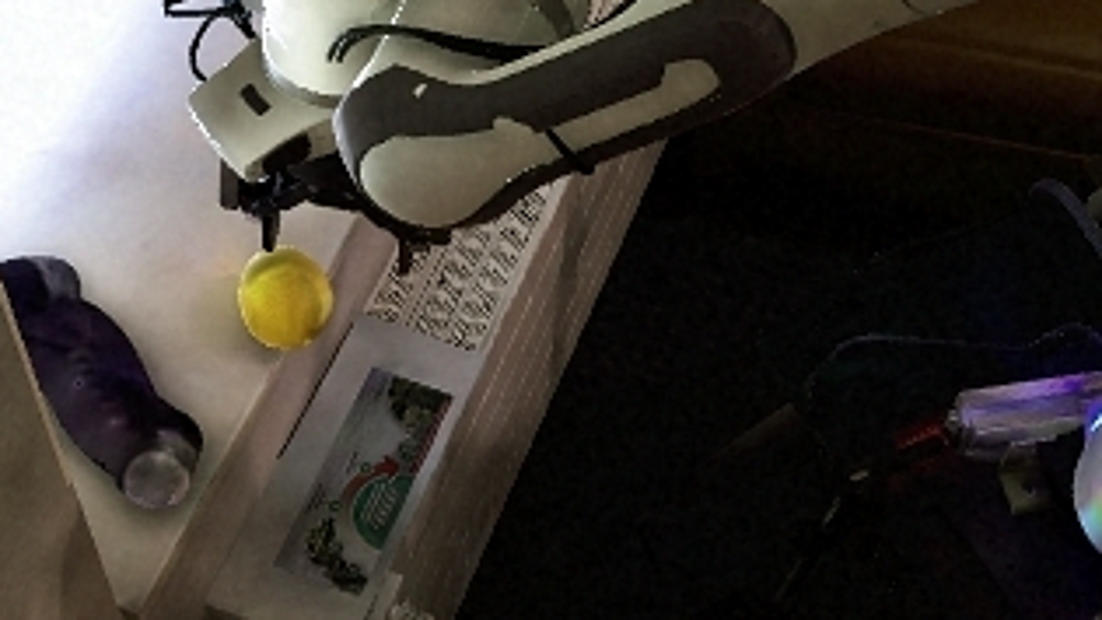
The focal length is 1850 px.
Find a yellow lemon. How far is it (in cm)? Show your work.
Location: (285, 299)
Opposite edges: (285, 249), (285, 349)
Apparent size = 349 - 249 = 100 px
Real size ≈ 7.4 cm
Distance from the camera = focal length · real size / apparent size = 1850 · 7.4 / 100 = 136.9 cm
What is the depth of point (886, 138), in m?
2.218
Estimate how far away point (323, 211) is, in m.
1.449
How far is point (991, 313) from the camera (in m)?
1.532
